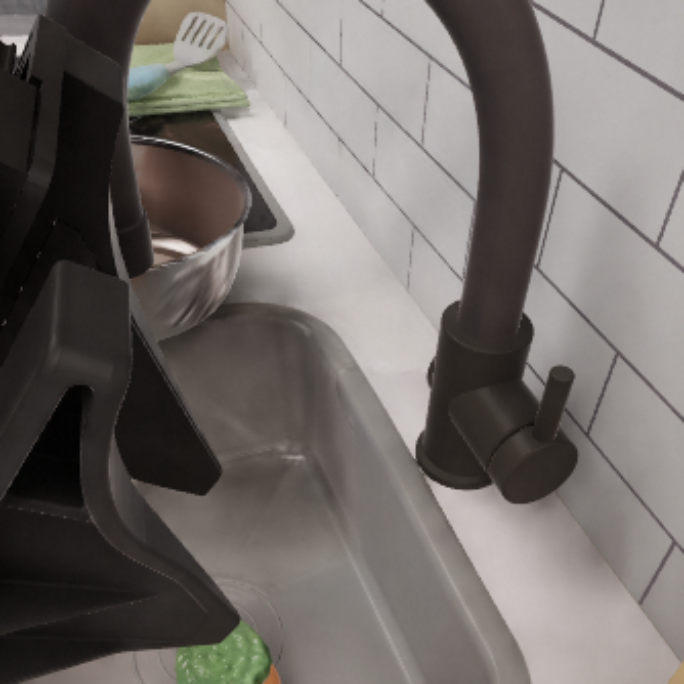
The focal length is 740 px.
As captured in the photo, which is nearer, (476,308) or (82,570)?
(82,570)

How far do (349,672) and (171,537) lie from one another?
6.15 inches

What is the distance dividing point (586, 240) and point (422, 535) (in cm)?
11.3

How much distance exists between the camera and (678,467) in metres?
0.206

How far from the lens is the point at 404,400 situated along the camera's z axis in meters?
0.315

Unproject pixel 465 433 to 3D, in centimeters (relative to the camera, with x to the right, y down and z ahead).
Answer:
(4.3, 3.1, 24.7)

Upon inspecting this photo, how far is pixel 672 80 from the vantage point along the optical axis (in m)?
0.190

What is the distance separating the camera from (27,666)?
16.2 cm

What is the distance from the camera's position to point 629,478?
23.0 centimetres

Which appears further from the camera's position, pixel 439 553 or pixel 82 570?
pixel 439 553

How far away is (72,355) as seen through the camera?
98 mm

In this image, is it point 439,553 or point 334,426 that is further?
point 334,426

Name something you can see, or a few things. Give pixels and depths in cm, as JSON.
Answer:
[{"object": "green folded cloth", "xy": [207, 91], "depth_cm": 53.5}, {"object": "utensil", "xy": [160, 72], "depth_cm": 52.8}, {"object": "tap lever", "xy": [517, 474], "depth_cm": 22.5}]

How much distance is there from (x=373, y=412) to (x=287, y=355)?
71 mm

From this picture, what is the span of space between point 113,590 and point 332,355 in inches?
7.06

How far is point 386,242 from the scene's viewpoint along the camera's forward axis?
39.5cm

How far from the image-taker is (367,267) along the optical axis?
396mm

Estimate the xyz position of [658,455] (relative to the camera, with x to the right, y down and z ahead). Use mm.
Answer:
(97, 35, 214)
